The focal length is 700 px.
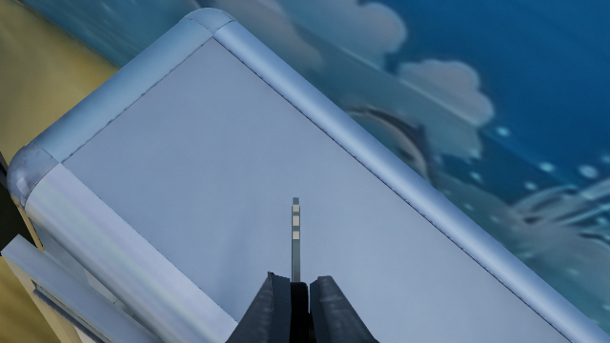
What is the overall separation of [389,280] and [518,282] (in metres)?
0.043

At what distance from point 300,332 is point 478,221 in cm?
25.8

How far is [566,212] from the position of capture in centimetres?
32.6

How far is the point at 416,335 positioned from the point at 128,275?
0.087 meters

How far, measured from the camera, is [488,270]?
22.2cm

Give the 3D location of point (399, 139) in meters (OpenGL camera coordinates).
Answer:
(0.049, 0.017, -0.363)

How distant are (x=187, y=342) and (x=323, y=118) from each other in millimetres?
83

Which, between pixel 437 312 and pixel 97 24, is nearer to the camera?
pixel 437 312

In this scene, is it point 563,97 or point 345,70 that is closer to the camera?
point 563,97

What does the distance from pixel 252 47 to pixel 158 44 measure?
31mm

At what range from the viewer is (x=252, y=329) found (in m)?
0.111

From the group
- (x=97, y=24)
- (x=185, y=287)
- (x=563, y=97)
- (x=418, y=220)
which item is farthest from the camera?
(x=97, y=24)

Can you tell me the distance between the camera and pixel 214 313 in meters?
0.199

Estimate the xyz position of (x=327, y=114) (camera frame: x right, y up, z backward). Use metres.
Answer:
(0.007, 0.019, -0.231)

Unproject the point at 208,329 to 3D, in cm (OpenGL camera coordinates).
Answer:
(-2.7, -4.4, -19.8)

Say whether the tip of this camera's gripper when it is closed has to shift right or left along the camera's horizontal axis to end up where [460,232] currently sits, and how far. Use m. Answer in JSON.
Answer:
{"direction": "right", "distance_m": 0.051}

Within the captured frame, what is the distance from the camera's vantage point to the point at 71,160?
0.209 meters

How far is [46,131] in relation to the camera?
0.214m

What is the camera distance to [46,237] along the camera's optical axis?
0.240 metres

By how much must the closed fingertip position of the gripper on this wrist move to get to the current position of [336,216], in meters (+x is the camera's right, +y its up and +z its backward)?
(0.012, 0.006, -0.077)

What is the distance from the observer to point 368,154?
22.9 centimetres

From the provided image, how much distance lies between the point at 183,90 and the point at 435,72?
11.9 centimetres

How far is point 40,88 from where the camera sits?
0.520 meters

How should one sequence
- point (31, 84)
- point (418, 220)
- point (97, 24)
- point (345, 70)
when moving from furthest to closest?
point (31, 84)
point (97, 24)
point (345, 70)
point (418, 220)

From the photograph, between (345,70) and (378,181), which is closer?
(378,181)

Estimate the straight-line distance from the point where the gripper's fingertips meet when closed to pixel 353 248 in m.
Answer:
0.076

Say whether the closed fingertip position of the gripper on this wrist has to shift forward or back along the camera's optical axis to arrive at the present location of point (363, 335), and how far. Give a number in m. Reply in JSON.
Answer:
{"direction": "back", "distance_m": 0.036}
